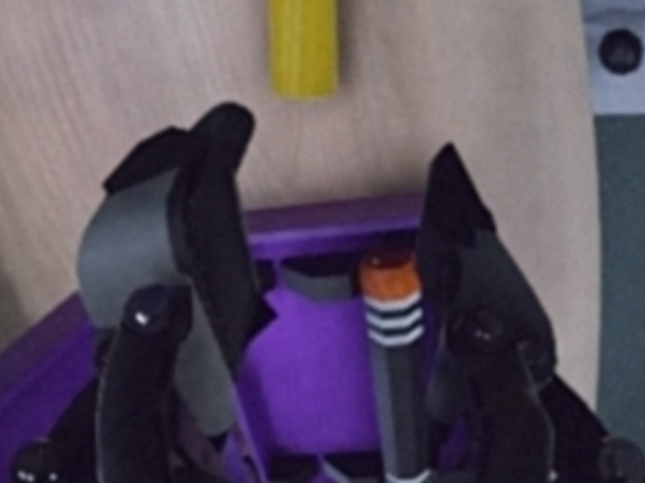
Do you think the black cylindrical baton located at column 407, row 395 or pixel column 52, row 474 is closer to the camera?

Pixel column 52, row 474, by the look of it.

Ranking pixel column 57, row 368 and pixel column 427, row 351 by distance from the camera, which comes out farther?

Pixel column 427, row 351 sits farther back.

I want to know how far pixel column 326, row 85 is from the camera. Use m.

Roughly 0.185 m.

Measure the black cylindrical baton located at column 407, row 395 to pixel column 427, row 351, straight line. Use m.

It comes to 0.032 m.

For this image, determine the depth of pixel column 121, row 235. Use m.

Roughly 0.085 m.

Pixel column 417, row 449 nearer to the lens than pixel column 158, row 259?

nope

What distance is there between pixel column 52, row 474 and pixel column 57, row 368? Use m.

Somewhere around 0.113 m.

